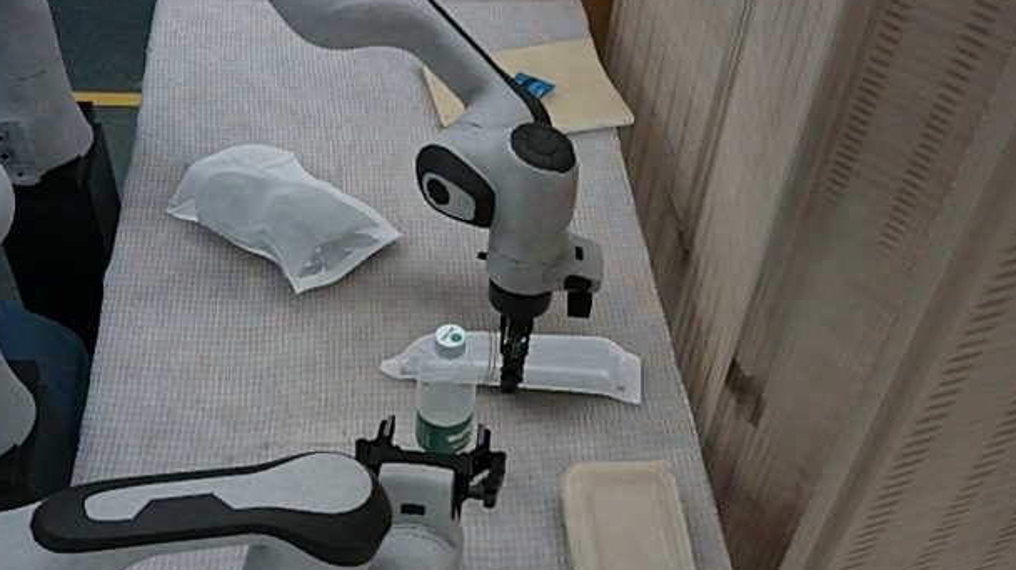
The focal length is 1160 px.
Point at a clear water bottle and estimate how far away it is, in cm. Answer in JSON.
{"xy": [436, 394], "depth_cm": 117.6}
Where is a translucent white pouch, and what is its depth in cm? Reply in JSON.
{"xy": [244, 205], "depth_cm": 147.1}
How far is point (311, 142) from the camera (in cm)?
168.7
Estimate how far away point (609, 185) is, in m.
1.670
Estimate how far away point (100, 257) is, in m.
1.694
